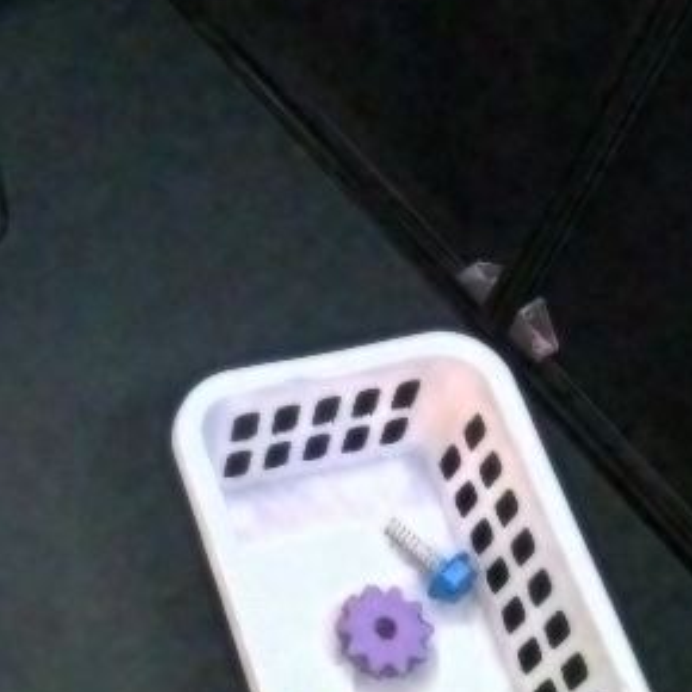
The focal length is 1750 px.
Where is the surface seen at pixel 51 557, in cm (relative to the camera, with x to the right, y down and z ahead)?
(-17.1, 12.3, 101.1)

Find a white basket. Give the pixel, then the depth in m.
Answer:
[309, 566], 1.036 m

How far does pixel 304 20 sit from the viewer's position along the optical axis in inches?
46.25

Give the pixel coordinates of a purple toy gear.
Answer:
(366, 609)

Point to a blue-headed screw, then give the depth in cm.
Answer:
[449,583], 102.0 cm

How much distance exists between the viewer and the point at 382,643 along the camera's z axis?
990 mm

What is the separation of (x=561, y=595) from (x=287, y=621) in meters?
0.160

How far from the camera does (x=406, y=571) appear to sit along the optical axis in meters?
1.049

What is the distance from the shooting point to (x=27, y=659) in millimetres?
976

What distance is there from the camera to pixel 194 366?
1.098 metres

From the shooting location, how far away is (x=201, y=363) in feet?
3.609

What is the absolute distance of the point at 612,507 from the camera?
1.110 metres

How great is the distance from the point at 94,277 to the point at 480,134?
0.856 ft

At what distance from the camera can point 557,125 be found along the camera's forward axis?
3.369ft

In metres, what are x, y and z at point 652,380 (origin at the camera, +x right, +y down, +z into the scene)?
(0.184, 0.021, 1.075)
